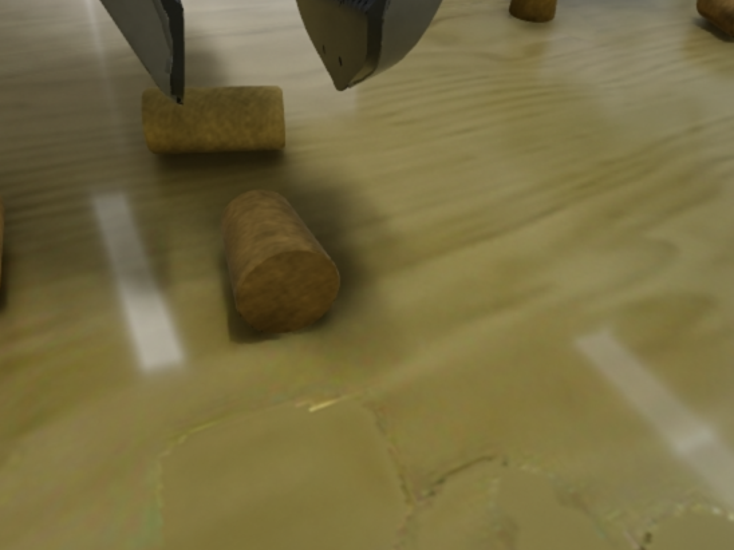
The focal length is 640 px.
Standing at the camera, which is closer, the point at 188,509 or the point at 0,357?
the point at 188,509

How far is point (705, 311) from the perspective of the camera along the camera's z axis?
15.4 centimetres

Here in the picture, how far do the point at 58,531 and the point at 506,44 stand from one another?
249 mm

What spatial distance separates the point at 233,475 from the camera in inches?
4.57

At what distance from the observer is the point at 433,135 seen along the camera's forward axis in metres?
0.21

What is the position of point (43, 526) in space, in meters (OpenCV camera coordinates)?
(-0.053, 0.041, 0.108)

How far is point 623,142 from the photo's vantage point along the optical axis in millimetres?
216

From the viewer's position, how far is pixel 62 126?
8.08 inches

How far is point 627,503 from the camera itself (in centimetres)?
11.5

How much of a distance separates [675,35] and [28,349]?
0.987ft

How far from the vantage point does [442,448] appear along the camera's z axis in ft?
0.40

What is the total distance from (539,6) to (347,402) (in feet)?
0.78

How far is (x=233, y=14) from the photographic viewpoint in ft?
0.94

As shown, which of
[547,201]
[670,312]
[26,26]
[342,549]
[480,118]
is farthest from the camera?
[26,26]

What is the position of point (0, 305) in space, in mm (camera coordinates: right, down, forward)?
(-81, 7, 145)

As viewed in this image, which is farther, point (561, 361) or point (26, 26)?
point (26, 26)

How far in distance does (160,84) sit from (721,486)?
126 millimetres

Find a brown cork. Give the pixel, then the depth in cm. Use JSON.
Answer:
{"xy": [296, 281], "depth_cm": 13.4}

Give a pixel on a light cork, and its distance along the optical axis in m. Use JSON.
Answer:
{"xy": [239, 106], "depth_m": 0.184}
